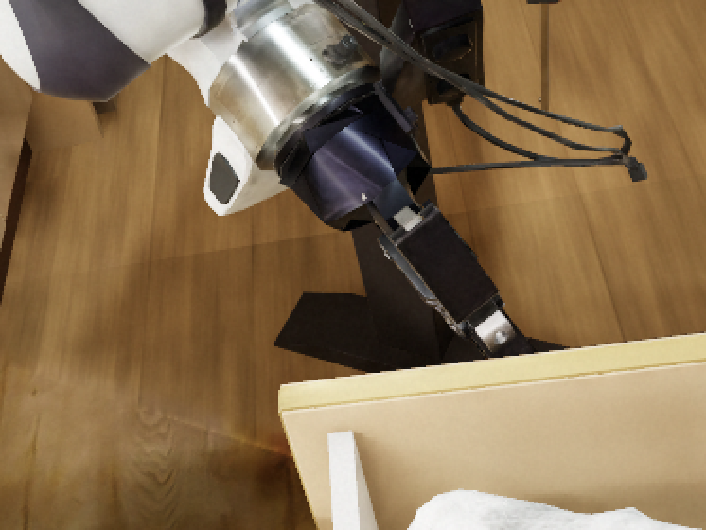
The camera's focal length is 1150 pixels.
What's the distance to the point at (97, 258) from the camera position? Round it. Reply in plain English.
The point at (97, 258) lies at roughly 1.7 metres from the camera.
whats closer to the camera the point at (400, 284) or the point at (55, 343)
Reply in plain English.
The point at (400, 284) and the point at (55, 343) differ in depth, and the closer of them is the point at (400, 284).
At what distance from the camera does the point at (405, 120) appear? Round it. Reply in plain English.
Looking through the camera, the point at (405, 120) is about 0.6 metres away.
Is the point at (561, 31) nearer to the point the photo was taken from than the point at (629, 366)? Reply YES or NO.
NO
